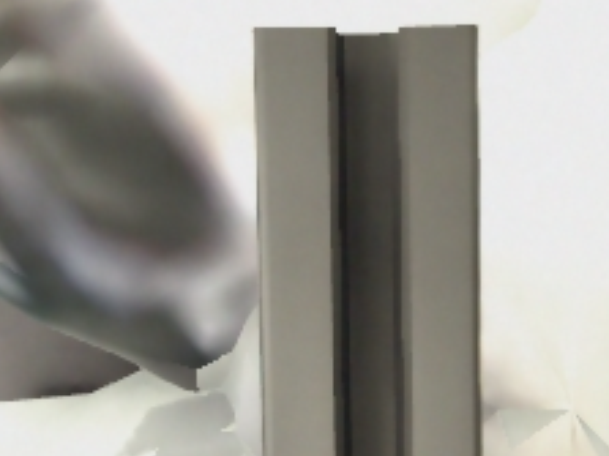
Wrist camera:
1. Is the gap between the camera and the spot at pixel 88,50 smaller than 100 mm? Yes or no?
no
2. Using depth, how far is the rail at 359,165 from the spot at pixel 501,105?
~55 mm
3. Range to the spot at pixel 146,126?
~180 mm
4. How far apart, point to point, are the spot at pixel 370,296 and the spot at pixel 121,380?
~93 mm
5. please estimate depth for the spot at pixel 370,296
~133 mm
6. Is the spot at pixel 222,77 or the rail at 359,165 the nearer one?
the rail at 359,165
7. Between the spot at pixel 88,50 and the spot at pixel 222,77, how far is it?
~16 mm
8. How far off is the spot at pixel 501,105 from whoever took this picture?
~182 mm
